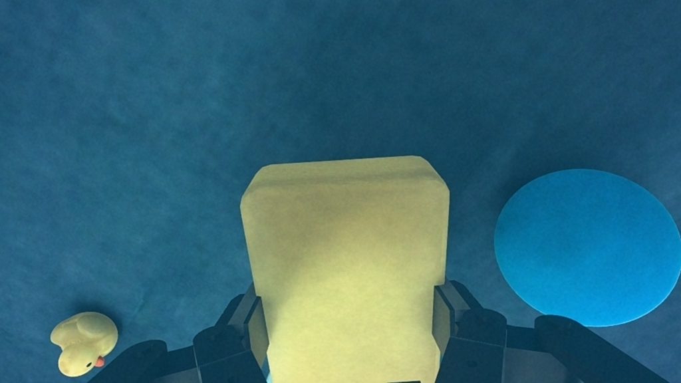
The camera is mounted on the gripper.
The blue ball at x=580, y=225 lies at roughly 12 cm from the camera.
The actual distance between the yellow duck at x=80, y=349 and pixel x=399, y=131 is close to 24 cm.
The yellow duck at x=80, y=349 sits 22 cm from the camera.
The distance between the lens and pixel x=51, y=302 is 25 cm.
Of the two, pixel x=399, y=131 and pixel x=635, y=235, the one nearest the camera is pixel x=635, y=235.
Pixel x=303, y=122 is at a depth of 17 cm.
